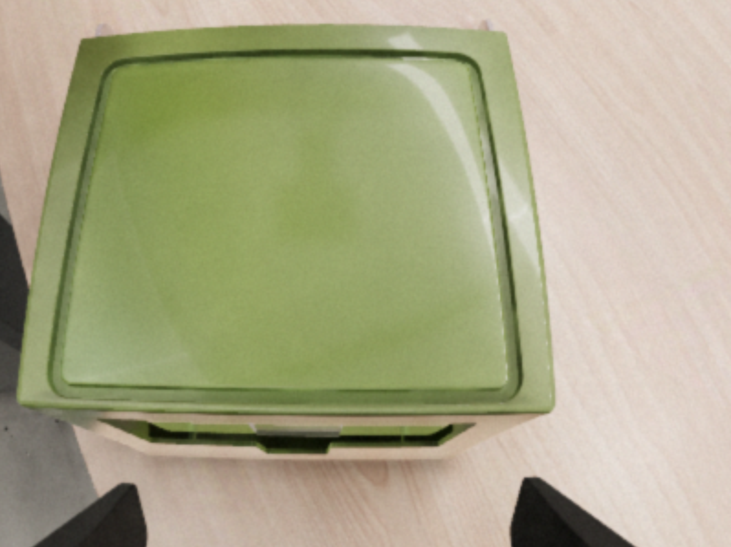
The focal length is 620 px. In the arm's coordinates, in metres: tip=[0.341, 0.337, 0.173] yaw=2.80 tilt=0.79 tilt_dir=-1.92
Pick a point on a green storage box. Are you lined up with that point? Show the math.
Green storage box: at (352, 189)
Spot straight below the gripper: (324, 511)
Offset right in the image ≈ 0.007 m
Offset up in the image ≈ 0.083 m
Image right, in the arm's axes = (cos(yaw), sin(yaw)) = (cos(2.80), sin(2.80)) = (-0.942, 0.335)
Image up, in the arm's axes = (-sin(yaw), cos(yaw)) = (-0.335, -0.942)
Move = offset right * image right + offset up * image up = 0.007 * (-0.942, 0.335) + 0.083 * (-0.335, -0.942) = (-0.034, -0.076) m
Goal = tip + move = (0.341, 0.337) + (-0.034, -0.076) = (0.307, 0.261) m
Distance to move = sqrt((-0.034)^2 + (-0.076)^2) = 0.083 m
Lined up (within 0.02 m)? 0.083 >= 0.02, so no
